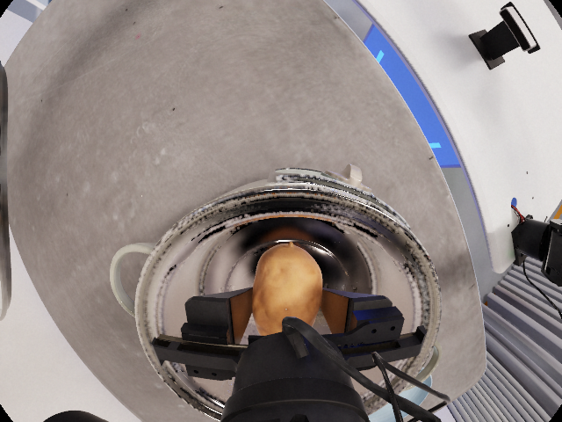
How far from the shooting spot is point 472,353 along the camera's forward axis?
0.956ft

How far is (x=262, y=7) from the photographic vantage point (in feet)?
0.757

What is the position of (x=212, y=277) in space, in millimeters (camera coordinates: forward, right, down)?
(226, -70, 68)

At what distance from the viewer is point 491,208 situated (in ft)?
0.831

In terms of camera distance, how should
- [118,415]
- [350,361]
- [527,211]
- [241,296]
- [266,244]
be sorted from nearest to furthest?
[350,361] → [241,296] → [266,244] → [527,211] → [118,415]

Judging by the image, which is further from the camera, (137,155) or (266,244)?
(137,155)

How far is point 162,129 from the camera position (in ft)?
0.835

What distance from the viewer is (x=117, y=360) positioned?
306mm

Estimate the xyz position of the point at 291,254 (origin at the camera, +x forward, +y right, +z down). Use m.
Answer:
(0.180, 0.009, 0.034)

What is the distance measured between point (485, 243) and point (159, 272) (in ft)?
5.193

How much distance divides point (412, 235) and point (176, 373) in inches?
8.46

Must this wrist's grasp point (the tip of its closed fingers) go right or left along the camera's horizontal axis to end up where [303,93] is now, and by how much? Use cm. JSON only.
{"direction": "right", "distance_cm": 2.0}

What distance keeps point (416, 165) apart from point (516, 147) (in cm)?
22.3

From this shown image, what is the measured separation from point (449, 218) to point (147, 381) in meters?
0.574

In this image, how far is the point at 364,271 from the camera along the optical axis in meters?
0.224

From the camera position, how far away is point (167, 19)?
0.764 ft

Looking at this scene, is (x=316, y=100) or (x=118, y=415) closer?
(x=316, y=100)

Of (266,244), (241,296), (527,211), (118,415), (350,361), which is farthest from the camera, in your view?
(118,415)

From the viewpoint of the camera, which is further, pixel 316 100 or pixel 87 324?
pixel 87 324

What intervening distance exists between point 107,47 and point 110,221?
0.919 feet

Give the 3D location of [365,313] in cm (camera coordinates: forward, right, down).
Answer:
(12.1, 4.9, 5.9)

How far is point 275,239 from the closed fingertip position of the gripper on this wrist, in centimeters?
4.9

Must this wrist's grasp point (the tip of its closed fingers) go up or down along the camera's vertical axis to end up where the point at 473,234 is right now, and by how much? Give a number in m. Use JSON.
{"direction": "down", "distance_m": 0.061}

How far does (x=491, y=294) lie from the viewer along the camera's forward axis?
1.010 metres

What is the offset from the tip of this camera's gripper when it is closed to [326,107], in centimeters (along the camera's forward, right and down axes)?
(4.4, 4.6, -19.0)

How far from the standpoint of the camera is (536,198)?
24.2cm

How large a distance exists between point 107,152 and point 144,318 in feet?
0.791
